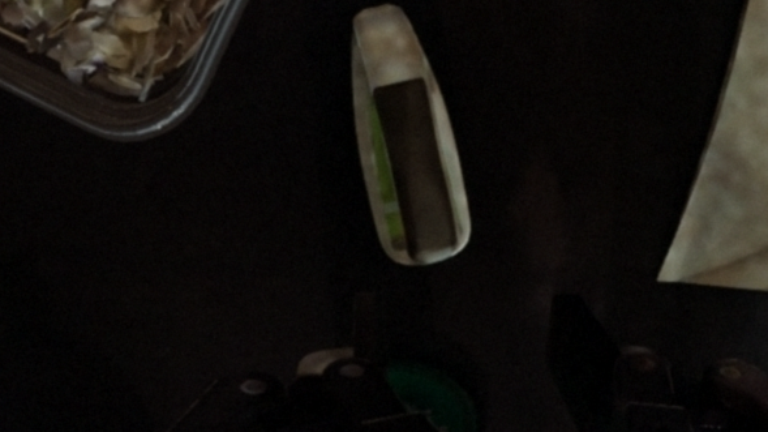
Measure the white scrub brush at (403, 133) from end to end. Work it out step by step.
Actual span ≈ 9.5 cm
Edge pixels: (375, 7), (432, 262)
Span in pixels = √((432 - 375)² + (262 - 7)²) = 261 px
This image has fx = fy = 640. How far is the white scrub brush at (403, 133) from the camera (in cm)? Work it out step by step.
Distance from the camera = focal length · actual span / span in pixels = 640 · 9.5 / 261 = 23.3 cm
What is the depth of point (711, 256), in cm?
29.2
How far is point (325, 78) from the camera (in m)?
0.27
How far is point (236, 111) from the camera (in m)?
0.27
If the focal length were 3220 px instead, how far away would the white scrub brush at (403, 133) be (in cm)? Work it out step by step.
Distance from the camera = focal length · actual span / span in pixels = 3220 · 9.5 / 261 = 117.2 cm
